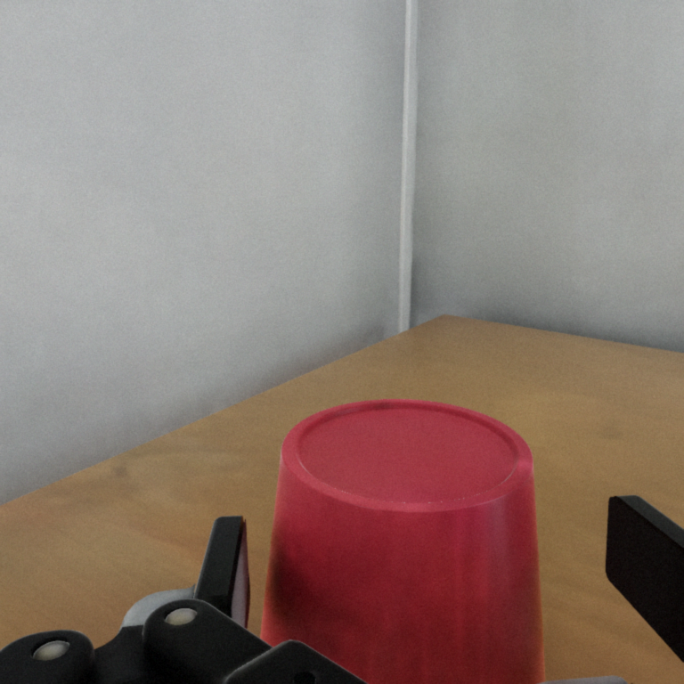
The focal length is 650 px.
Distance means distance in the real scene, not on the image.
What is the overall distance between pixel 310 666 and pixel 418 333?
1.469 feet

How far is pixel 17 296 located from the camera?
0.349 m

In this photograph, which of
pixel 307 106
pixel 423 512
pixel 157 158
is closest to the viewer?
pixel 423 512

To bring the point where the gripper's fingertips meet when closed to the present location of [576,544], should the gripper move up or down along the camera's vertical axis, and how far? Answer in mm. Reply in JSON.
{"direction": "down", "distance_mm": 32}

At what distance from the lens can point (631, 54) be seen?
0.482 m

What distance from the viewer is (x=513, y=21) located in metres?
0.530

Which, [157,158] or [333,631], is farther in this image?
[157,158]

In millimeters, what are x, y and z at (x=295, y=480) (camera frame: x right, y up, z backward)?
(-10, -29, -135)

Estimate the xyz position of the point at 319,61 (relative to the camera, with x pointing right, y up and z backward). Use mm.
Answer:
(-17, 216, -496)

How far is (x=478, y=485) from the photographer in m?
0.133

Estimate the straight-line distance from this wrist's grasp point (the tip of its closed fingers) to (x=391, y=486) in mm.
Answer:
38

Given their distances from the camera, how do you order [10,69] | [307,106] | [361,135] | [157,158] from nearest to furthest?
1. [10,69]
2. [157,158]
3. [307,106]
4. [361,135]

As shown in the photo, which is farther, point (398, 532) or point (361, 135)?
point (361, 135)

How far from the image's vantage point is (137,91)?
381 mm

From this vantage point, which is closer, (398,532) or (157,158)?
(398,532)

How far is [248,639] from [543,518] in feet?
0.639

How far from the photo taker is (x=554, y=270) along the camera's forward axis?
0.560m

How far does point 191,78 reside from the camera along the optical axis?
0.409 meters

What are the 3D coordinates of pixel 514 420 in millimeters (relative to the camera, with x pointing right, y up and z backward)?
(95, -44, -357)

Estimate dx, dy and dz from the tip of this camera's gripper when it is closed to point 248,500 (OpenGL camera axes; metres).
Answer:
(-0.060, -0.022, -0.112)

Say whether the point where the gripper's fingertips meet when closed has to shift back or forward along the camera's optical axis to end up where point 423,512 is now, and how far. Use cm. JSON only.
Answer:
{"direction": "back", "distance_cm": 4.4}

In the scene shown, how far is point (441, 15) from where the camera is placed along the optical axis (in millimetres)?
567

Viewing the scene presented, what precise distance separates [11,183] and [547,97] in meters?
0.408

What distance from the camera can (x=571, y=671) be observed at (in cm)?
18.7

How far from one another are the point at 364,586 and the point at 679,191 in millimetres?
465

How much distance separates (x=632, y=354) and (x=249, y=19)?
35.8 cm

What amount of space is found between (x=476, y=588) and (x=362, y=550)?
24 mm
